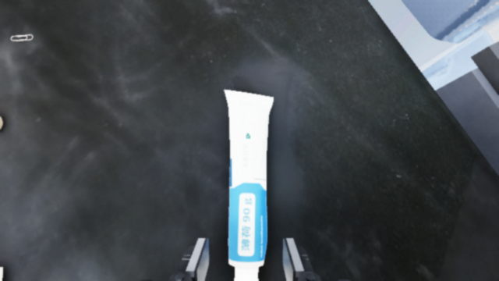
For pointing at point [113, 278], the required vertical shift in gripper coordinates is down.
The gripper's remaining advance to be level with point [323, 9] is 16.4 cm.
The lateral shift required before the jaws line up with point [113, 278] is 13.2 cm to the left.
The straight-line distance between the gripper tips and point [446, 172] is 23.5 cm.
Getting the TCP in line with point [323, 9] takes 9.5 cm to the right and 22.0 cm up.
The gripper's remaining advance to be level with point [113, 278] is 5.4 cm.
